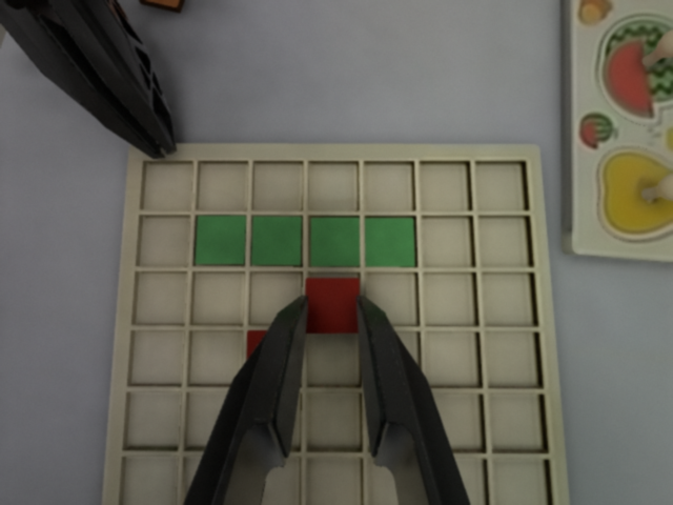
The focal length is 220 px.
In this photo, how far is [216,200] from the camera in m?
0.114

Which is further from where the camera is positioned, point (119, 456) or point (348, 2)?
point (348, 2)

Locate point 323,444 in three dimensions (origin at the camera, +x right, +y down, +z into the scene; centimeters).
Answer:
(-0.6, 9.2, 10.4)

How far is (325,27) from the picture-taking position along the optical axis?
125 millimetres

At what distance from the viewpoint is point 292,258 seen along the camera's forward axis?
108 millimetres

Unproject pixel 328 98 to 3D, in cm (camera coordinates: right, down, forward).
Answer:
(-0.4, -8.7, 12.2)

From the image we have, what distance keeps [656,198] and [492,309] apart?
10.2 cm

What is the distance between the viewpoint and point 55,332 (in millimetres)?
112

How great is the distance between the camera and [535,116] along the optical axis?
0.120 metres

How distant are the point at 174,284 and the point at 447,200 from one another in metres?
0.148

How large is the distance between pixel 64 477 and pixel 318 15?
0.279 m

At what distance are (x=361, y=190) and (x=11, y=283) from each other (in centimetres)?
19.1

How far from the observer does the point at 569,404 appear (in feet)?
0.354

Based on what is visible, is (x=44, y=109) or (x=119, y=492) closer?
(x=119, y=492)

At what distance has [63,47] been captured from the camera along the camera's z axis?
0.081m

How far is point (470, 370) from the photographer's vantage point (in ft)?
0.348
